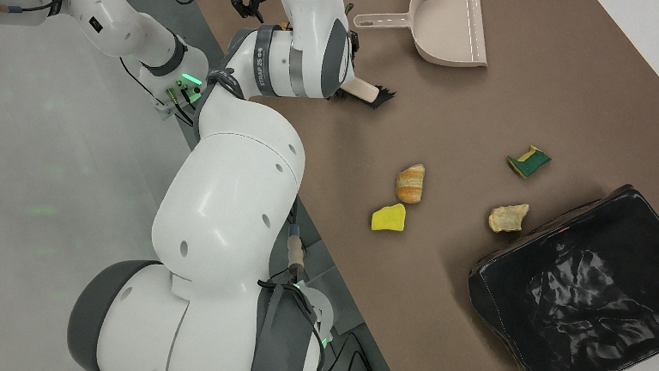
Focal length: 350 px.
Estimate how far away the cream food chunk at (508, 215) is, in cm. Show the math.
Real span: about 5.2 cm
Edge pixels: (508, 206), (510, 230)
Span in the image = sqrt((510 - 508)^2 + (230 - 206)^2) = 24 px
Depth = focal length * real span / span in the image = 350 * 5.2 / 24 = 75.8 cm
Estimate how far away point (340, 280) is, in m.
1.328
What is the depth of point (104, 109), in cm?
130.8
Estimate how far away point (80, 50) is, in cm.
136.1
